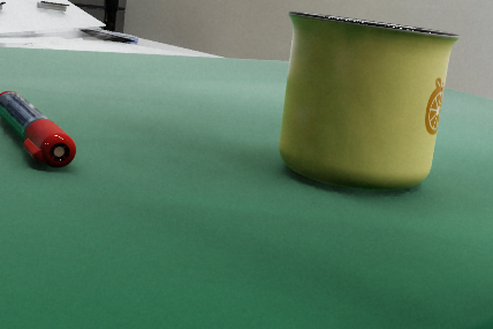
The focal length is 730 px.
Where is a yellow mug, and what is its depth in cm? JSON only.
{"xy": [369, 121], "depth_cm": 37.2}
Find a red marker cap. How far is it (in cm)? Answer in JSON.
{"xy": [42, 136], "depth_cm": 34.5}
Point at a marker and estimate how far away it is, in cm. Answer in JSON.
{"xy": [8, 107], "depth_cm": 41.1}
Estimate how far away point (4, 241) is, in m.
0.25
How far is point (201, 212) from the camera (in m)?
0.31
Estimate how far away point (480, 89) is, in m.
1.72
